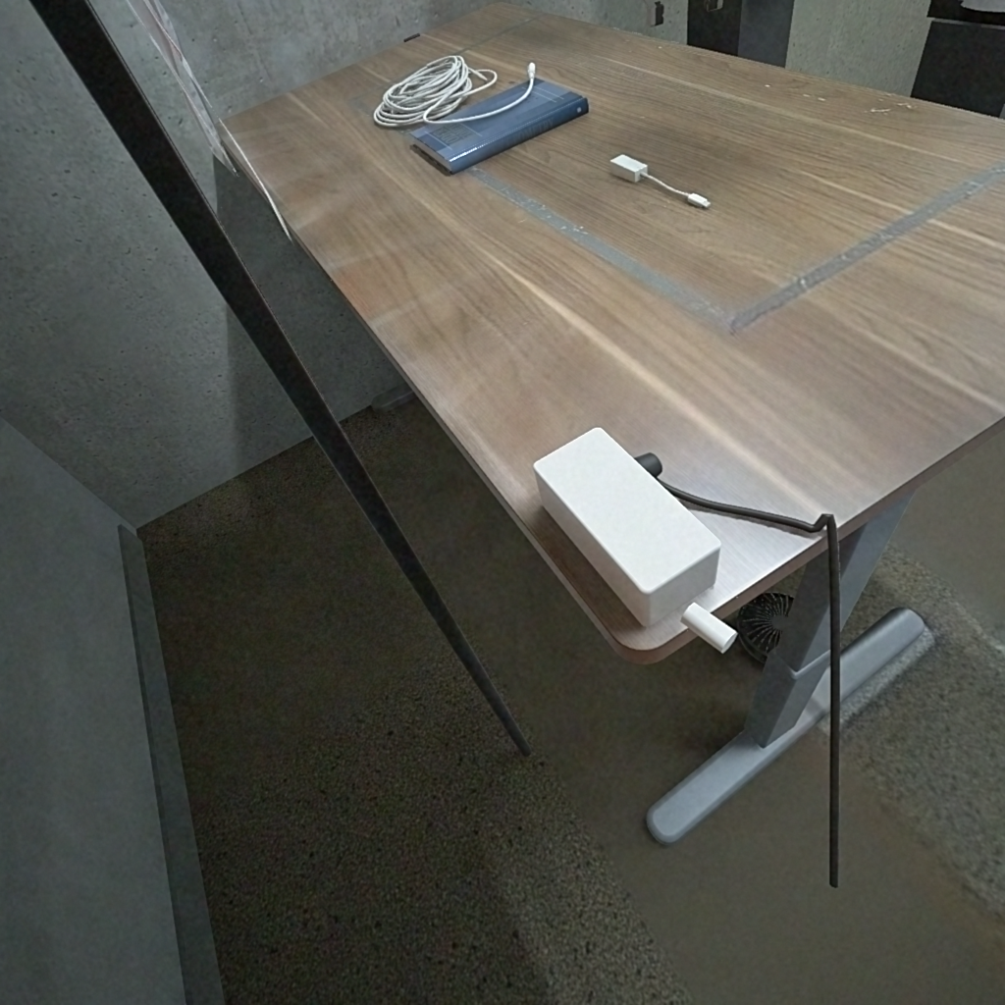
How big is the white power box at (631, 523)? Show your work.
Real span ≈ 14.1 cm
Edge pixels: (571, 441), (688, 601)
Span in pixels = √((688 - 571)² + (601 - 441)²) = 198 px
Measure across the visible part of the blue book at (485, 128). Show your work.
Real span ≈ 24.6 cm
Edge pixels: (426, 155), (572, 91)
Span in pixels = √((572 - 426)² + (155 - 91)²) = 159 px
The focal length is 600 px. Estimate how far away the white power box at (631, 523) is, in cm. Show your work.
Depth = focal length × real span / span in pixels = 600 × 14.1 / 198 = 42.7 cm
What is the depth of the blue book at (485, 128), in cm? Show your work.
Depth = focal length × real span / span in pixels = 600 × 24.6 / 159 = 92.8 cm
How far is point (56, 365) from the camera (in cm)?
144.6
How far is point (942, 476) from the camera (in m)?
1.38
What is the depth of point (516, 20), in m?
1.29
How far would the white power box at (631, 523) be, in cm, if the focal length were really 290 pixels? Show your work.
Depth = focal length × real span / span in pixels = 290 × 14.1 / 198 = 20.7 cm
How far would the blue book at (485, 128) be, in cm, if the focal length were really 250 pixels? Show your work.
Depth = focal length × real span / span in pixels = 250 × 24.6 / 159 = 38.7 cm
